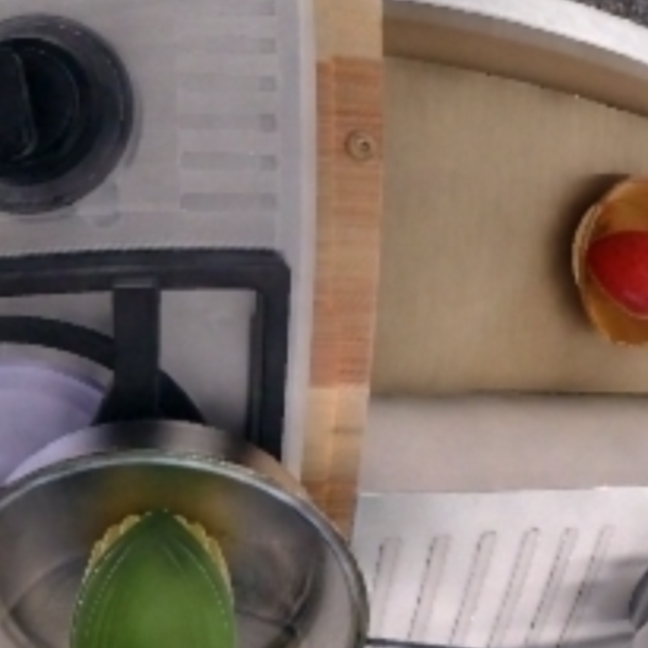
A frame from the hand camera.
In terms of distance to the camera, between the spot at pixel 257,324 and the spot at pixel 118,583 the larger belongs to the spot at pixel 257,324.
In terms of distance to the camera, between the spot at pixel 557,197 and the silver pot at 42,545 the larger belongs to the spot at pixel 557,197.
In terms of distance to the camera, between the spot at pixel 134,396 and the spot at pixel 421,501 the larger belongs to the spot at pixel 421,501.
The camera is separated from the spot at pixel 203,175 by 14.1 cm.
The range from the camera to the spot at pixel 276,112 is 14.1 cm.
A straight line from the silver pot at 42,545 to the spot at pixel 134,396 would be 4.6 cm long.
